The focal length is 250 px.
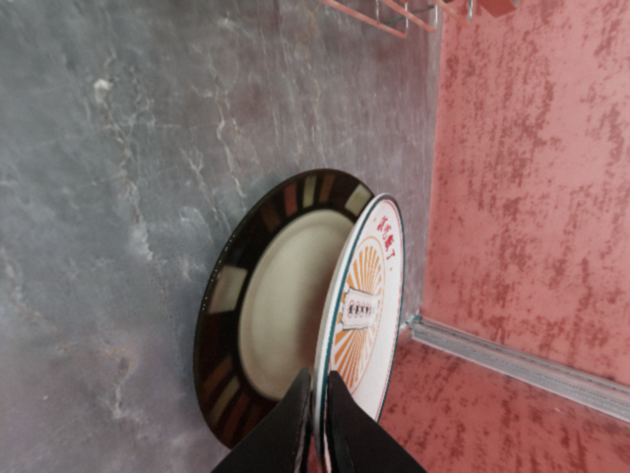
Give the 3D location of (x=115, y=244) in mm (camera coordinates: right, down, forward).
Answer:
(-96, 4, 121)

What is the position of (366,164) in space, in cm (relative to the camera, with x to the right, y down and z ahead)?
(5.7, -7.9, 27.5)

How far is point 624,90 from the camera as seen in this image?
294mm

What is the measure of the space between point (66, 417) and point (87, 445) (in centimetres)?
2.0

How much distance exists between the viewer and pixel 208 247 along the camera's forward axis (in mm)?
155

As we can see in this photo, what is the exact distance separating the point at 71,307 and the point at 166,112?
0.103m

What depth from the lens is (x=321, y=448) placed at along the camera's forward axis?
0.321 ft

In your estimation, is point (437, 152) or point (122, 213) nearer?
point (122, 213)

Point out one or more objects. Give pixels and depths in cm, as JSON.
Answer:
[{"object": "wire dish rack", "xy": [441, 3], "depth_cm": 16.9}]

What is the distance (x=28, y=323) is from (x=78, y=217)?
0.154 ft

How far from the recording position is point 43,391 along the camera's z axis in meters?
0.109

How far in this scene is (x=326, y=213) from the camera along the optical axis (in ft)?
0.689

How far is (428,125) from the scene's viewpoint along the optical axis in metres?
0.391

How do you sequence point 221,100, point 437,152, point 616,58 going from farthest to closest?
1. point 437,152
2. point 616,58
3. point 221,100

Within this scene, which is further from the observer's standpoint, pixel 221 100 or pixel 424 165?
pixel 424 165

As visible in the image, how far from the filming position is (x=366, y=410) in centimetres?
19.3

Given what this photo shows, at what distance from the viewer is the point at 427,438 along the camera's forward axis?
30.5 centimetres

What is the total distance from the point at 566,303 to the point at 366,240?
390 mm
